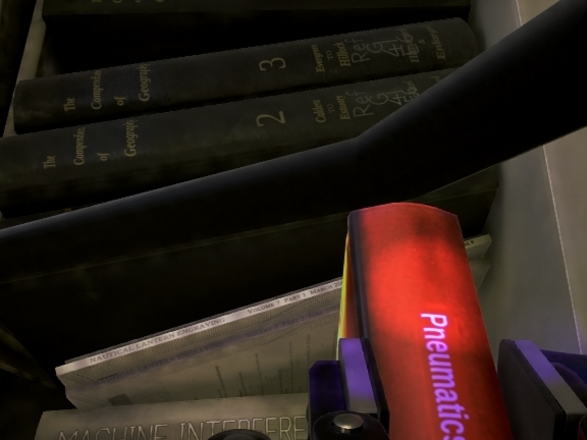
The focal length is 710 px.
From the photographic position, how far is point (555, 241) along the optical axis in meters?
0.30

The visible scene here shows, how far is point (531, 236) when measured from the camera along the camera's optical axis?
33.1 centimetres

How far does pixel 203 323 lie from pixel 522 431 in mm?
248

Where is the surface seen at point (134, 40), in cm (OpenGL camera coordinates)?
(-10.9, 12.3, -48.8)

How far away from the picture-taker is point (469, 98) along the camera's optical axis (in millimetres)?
20

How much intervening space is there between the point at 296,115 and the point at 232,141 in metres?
0.04

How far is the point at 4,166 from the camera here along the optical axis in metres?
0.39

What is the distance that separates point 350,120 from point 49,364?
9.51 inches

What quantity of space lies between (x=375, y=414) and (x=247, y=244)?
0.858 feet

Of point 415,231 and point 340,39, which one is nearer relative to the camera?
point 415,231

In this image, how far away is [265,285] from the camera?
425 mm

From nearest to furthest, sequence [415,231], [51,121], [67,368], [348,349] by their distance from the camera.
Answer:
[348,349], [415,231], [67,368], [51,121]

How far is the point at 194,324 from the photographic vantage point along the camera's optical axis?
0.39 m

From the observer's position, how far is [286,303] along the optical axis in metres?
0.38

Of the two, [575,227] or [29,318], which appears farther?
[29,318]

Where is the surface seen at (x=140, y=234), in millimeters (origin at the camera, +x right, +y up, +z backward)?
(-7, -1, -31)

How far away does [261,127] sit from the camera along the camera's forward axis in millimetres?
398
